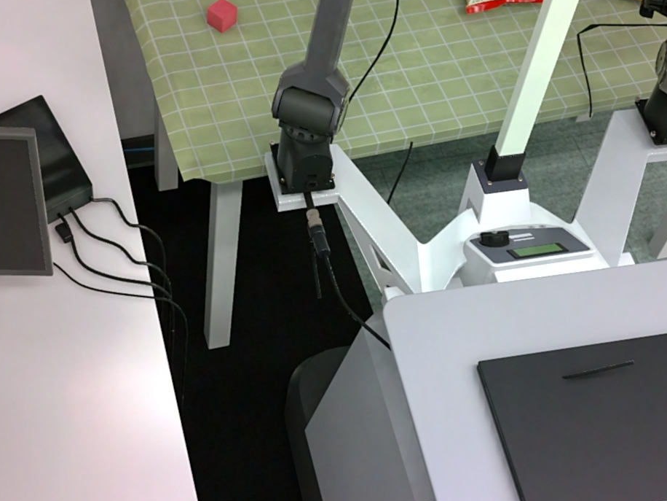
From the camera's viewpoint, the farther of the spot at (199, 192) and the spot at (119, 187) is the spot at (199, 192).
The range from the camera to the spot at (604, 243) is 1.86 metres.
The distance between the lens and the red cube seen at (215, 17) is 1.97 metres.
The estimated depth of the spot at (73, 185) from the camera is 1.70 metres.
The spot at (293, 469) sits 2.34 metres from the camera.
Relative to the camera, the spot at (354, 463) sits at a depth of 1.95 metres.
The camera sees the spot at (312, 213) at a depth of 1.72 metres.
